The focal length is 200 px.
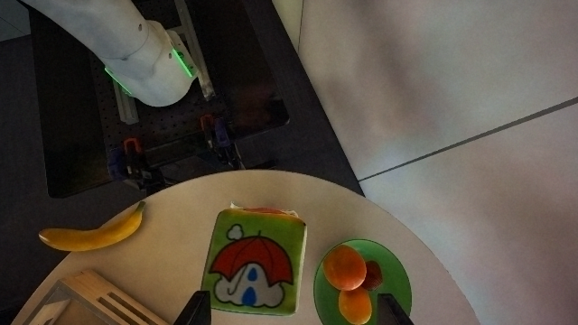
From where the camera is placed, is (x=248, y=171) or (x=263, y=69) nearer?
(x=248, y=171)

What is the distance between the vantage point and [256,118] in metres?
0.525

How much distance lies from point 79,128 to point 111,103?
3.90 inches

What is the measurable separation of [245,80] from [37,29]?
0.610 m

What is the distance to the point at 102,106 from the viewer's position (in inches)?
19.62

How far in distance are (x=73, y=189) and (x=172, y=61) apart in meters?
0.378

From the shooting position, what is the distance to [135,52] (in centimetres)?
35.7

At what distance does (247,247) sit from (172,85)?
1.477ft

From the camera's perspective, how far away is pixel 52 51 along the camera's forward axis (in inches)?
21.40

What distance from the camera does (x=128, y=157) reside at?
1.473 feet

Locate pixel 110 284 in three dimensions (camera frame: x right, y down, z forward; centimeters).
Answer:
(-32.6, 22.4, 35.9)

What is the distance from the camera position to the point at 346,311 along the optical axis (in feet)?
1.056

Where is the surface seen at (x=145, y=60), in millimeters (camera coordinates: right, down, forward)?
(-275, -197, 376)

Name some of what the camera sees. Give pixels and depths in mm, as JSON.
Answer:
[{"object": "orange fruit", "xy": [352, 266], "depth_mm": 310}, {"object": "colourful cube", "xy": [253, 280], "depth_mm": 158}, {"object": "yellow banana", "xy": [110, 236], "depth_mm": 346}]

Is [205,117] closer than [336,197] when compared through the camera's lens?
No

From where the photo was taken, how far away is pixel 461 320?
37.3 cm

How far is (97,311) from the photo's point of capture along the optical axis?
306 mm

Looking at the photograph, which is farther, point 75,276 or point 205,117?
point 205,117
